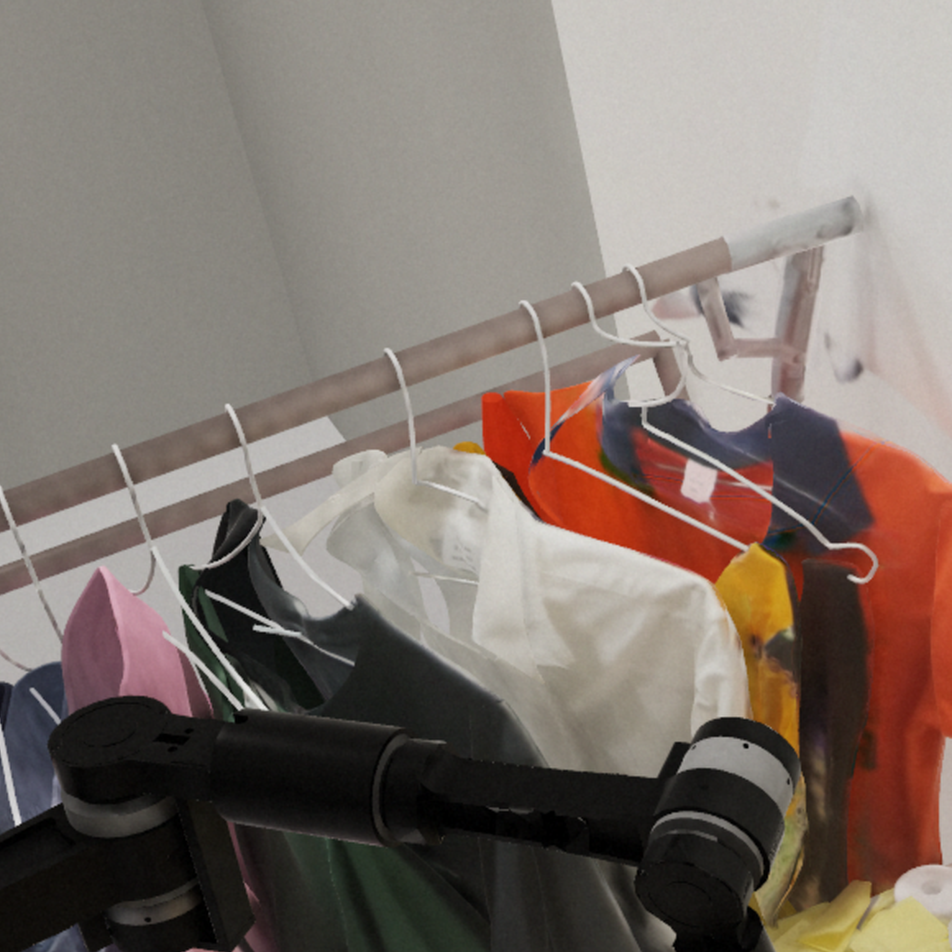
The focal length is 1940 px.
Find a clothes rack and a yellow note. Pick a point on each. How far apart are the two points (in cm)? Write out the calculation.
Clothes rack: pixel (795, 245), depth ~ 143.9 cm
Yellow note: pixel (885, 933), depth ~ 150.5 cm
Gap across the image ~ 52.8 cm
Depth gap = 150.5 - 143.9 = 6.6 cm
Total distance = sqrt(gap across the image**2 + depth gap**2) = sqrt(52.8**2 + 6.6**2) = 53.2 cm
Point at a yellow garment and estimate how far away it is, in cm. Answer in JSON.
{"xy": [757, 585], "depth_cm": 137.6}
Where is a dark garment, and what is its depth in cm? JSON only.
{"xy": [851, 645], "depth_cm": 143.9}
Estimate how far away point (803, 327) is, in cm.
151.0
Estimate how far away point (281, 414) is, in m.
1.362
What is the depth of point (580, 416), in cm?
163.3
